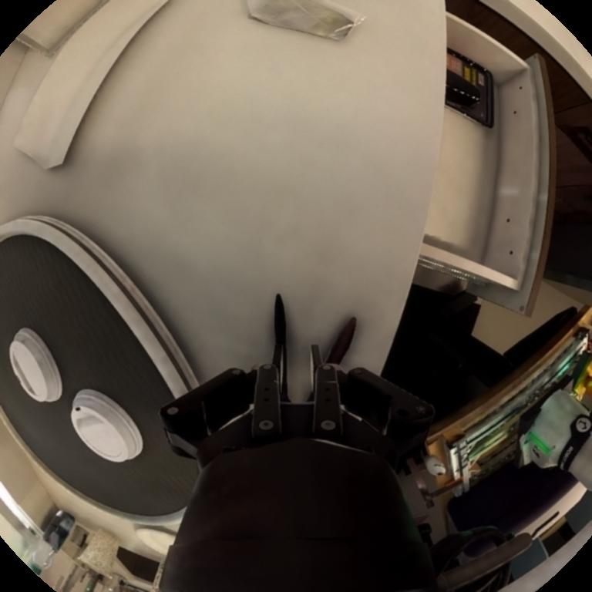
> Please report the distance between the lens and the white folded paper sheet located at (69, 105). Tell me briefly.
About 15.0cm from the camera.
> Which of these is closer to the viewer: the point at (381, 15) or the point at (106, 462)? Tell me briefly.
The point at (381, 15) is closest.
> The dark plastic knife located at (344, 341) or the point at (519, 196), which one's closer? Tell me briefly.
The dark plastic knife located at (344, 341), by the look of it.
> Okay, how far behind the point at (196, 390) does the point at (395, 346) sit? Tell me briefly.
It's 102.4cm deeper.
